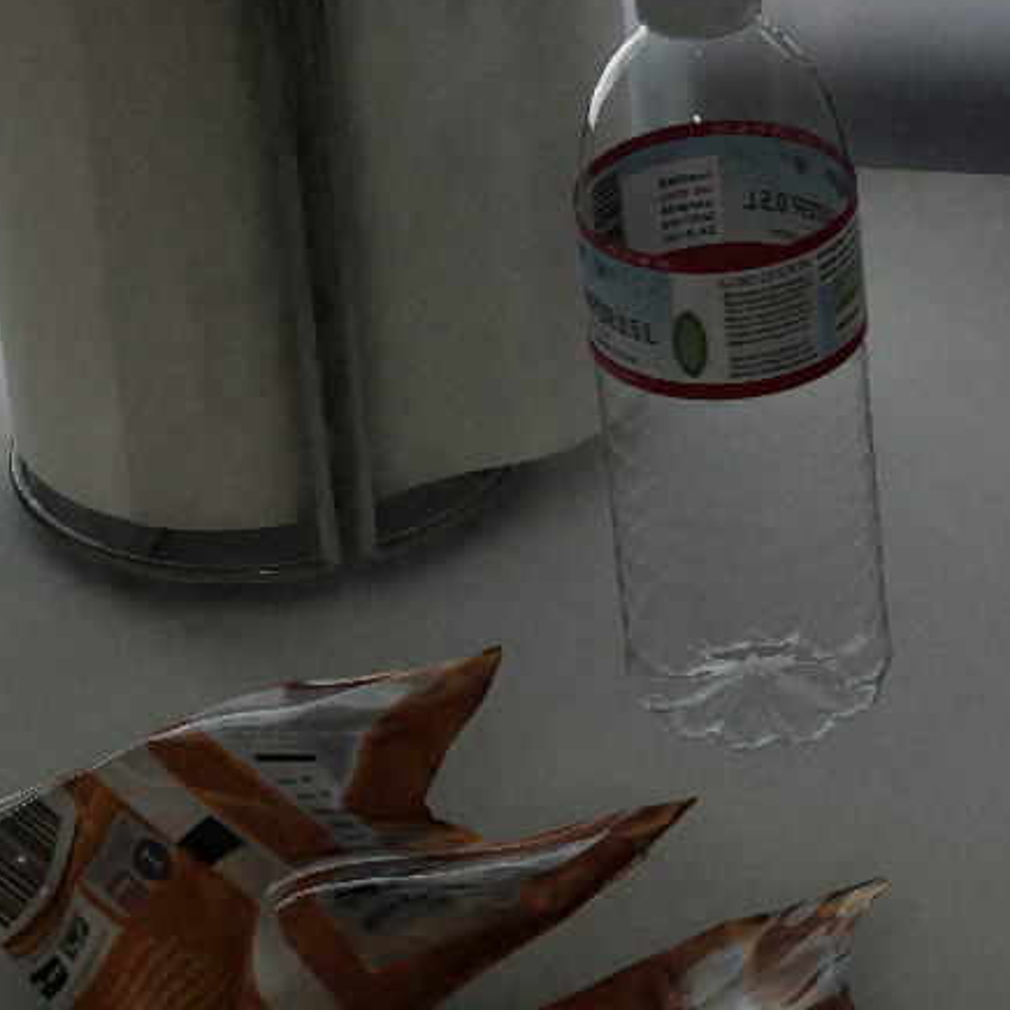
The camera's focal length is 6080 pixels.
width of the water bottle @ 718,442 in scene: 0.06 m
